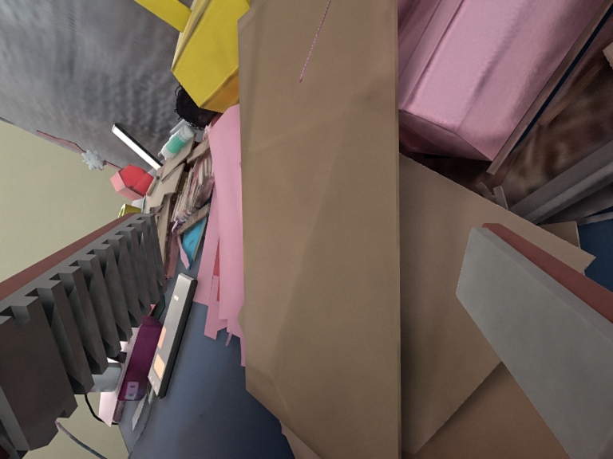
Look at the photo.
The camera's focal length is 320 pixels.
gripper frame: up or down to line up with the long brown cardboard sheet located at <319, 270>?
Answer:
down
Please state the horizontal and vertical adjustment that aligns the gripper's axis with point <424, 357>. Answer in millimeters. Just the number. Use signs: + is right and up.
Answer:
(53, -79)
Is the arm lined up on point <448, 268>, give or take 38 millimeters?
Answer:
no
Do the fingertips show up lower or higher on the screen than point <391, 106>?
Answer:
lower
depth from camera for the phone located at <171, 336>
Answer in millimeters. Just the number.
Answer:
443
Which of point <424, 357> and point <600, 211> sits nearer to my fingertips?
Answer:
point <424, 357>
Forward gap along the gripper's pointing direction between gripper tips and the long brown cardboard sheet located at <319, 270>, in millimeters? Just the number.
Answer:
101
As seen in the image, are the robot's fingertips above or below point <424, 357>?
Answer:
above
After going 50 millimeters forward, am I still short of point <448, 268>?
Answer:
yes
